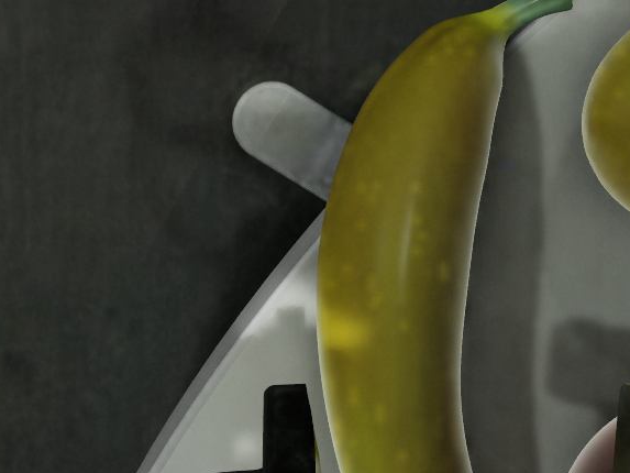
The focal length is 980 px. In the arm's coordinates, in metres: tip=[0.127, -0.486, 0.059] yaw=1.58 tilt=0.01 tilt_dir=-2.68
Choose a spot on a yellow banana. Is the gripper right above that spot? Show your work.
Yellow banana: pixel (426, 243)
Where the gripper would land: (413, 336)
Error right in the image: about 0.002 m
Error up in the image: about 0.020 m
Image right, in the arm's axes = (cos(yaw), sin(yaw)) = (cos(1.58), sin(1.58)) = (-0.009, 1.000)
Image up, in the arm's axes = (-sin(yaw), cos(yaw)) = (-1.000, -0.009)
Move = error right * image right + error up * image up = 0.002 * (-0.009, 1.000) + 0.020 * (-1.000, -0.009) = (-0.020, 0.002) m
Target = tip + move = (0.127, -0.486) + (-0.020, 0.002) = (0.107, -0.484) m
Distance to move = sqrt((-0.020)^2 + 0.002^2) = 0.02010 m
Lined up (within 0.02 m)? 0.02010 >= 0.02, so no
